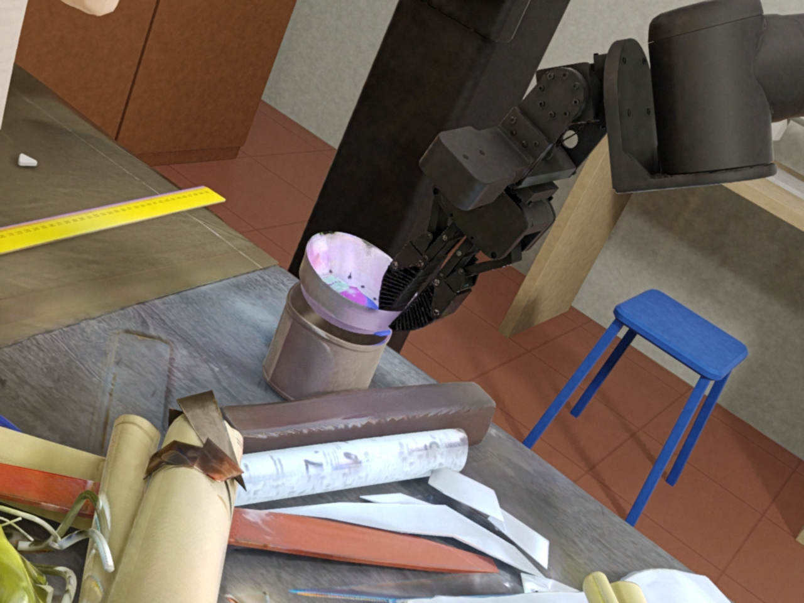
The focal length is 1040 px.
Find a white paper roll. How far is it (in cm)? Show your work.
Pixel: (426, 449)
Edge pixels: (346, 440), (353, 487)
Apparent size = √((353 - 346)² + (487 - 440)²) = 48 px
True size ≈ 3.7 cm
Distance from the camera = focal length · true size / apparent size = 1040 · 3.7 / 48 = 80.2 cm
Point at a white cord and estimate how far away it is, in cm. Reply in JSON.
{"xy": [101, 544], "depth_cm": 55.5}
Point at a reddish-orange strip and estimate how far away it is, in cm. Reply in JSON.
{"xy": [281, 534], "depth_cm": 71.7}
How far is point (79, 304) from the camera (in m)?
0.898
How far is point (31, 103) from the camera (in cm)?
121.9
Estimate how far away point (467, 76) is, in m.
1.249
